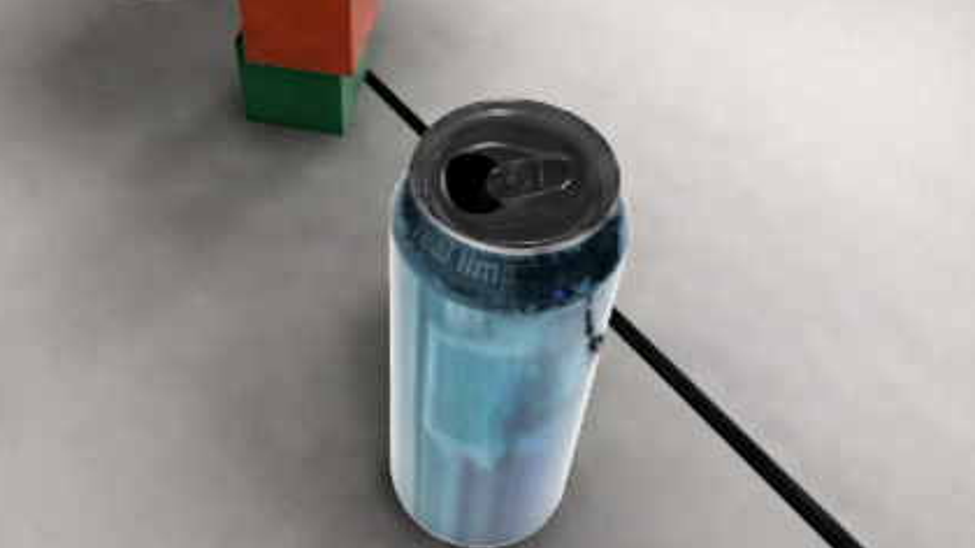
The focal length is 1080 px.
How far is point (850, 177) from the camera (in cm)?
50.7
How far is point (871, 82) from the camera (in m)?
0.548
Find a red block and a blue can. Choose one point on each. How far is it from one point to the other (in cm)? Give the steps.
Red block: at (286, 12), depth ≈ 45.4 cm
Blue can: at (549, 219), depth ≈ 27.3 cm
Difference in the image plane ≈ 13.1 cm
Depth difference = 45.4 - 27.3 = 18.1 cm
Total distance = √(difference in the image plane² + depth difference²) = √(13.1² + 18.1²) = 22.3 cm
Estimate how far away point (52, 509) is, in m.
0.403
